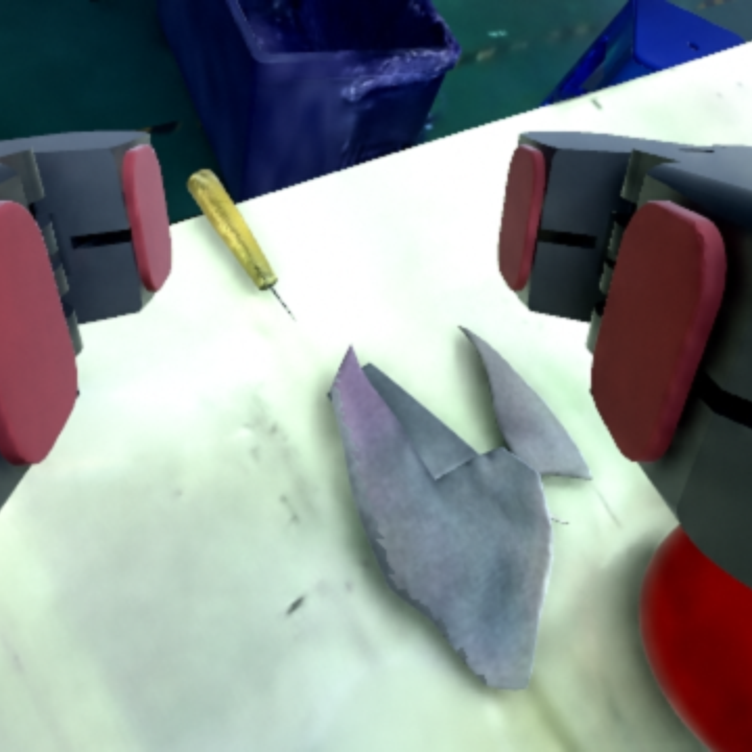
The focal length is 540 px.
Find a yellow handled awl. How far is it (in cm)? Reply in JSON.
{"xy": [264, 278], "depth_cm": 29.8}
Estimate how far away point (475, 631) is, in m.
0.240
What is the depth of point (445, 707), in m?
0.241
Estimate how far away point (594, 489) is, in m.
0.307
